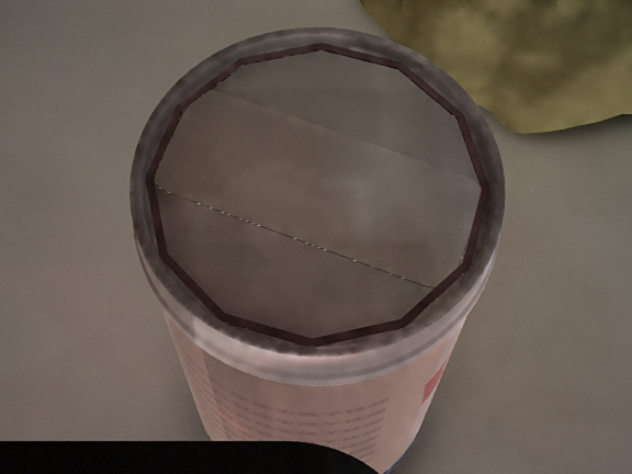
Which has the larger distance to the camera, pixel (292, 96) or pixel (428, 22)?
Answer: pixel (428, 22)
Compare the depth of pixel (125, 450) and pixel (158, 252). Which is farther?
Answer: pixel (158, 252)
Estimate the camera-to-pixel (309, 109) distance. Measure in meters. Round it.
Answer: 0.17
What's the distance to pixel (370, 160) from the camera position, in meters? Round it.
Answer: 0.17
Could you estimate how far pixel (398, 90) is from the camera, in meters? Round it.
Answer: 0.18
